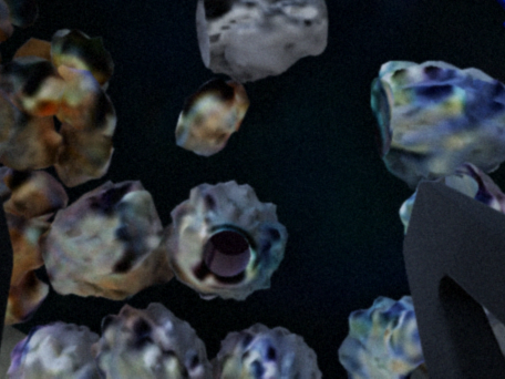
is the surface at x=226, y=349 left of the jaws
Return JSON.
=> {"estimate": false}
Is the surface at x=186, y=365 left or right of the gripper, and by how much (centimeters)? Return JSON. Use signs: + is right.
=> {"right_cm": -0.3}
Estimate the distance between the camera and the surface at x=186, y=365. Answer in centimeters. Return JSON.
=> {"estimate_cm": 21.0}
